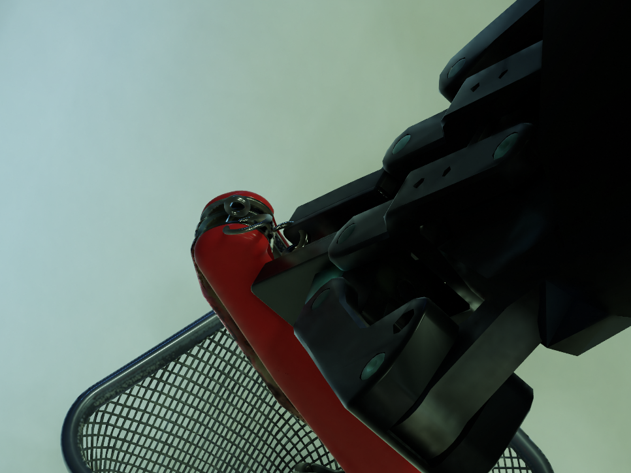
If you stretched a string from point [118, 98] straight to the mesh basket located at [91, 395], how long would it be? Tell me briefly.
That's roughly 20.4 centimeters.
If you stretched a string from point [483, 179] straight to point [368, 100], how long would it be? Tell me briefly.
That's roughly 37.4 centimeters.
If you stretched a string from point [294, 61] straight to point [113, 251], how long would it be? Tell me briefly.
That's roughly 9.4 centimeters.
